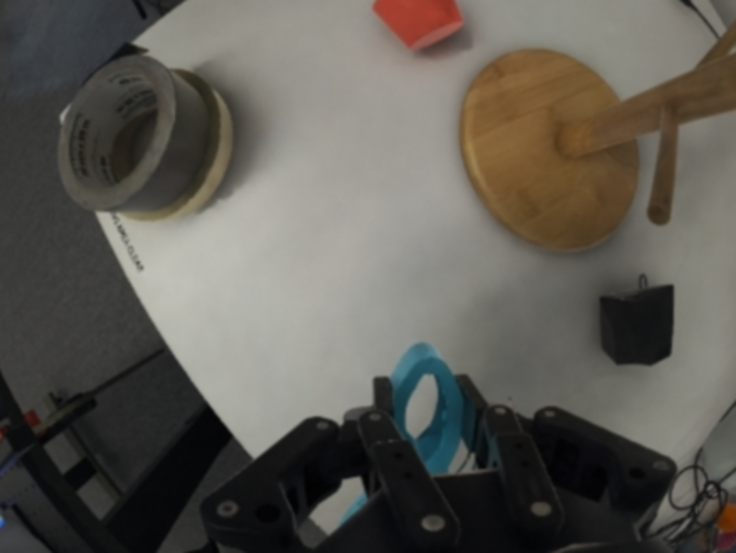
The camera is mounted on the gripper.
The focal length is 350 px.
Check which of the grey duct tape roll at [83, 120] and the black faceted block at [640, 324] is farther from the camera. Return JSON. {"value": "black faceted block"}
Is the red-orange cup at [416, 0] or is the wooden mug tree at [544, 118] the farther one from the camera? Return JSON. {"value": "wooden mug tree"}
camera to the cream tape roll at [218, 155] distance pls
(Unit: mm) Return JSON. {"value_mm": 216}
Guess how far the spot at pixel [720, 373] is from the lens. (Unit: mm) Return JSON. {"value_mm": 267}
